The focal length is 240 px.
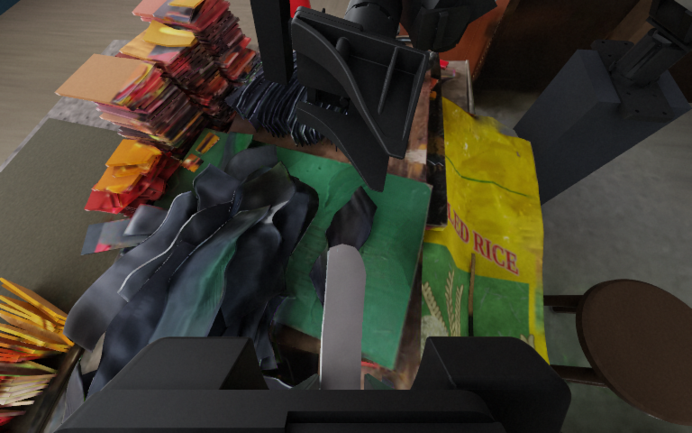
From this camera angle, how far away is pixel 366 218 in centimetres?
29.2

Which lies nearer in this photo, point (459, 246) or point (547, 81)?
point (459, 246)

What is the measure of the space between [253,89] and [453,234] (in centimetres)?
39.8

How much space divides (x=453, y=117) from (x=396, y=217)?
0.260 metres

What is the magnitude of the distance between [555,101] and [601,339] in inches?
20.84

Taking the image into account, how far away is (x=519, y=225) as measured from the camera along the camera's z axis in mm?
402

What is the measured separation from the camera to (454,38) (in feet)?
0.823

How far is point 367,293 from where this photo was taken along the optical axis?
26.9 centimetres

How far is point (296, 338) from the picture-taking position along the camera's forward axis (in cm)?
26.5

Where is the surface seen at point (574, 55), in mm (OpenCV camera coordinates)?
(437, -308, 461)

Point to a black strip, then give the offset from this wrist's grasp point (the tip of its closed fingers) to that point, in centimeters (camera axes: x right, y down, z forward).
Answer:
[257, 286], offset (-8.2, -2.7, 9.3)

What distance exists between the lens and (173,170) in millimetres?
347

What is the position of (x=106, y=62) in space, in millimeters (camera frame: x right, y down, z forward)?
(-300, -193, 302)

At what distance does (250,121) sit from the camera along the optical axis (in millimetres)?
378

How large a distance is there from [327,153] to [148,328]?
0.294 metres

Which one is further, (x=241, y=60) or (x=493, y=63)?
(x=493, y=63)

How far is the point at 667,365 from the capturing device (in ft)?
1.676

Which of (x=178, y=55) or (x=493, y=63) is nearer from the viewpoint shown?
(x=178, y=55)
